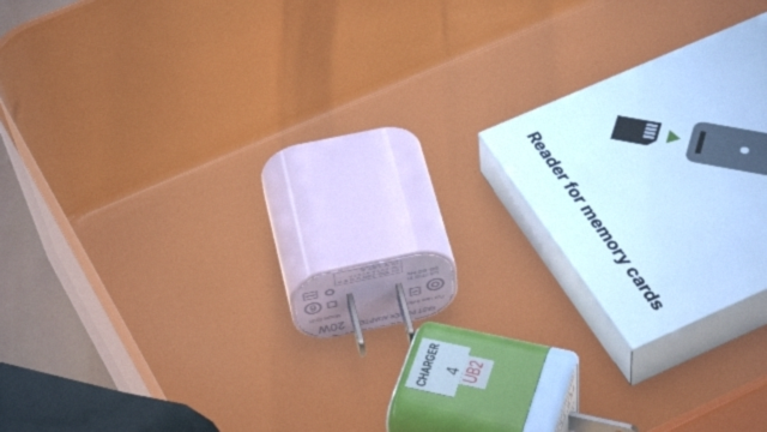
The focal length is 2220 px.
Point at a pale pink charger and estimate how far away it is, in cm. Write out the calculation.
Pixel: (373, 196)
Endpoints: (338, 136), (382, 327)
Span in the image = √((382 − 338)² + (327 − 136)²) = 196 px
Actual span ≈ 5.1 cm
Depth = focal length × actual span / span in the image = 2220 × 5.1 / 196 = 57.8 cm
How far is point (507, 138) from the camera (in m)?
0.590
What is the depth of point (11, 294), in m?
0.592
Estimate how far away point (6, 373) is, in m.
0.258
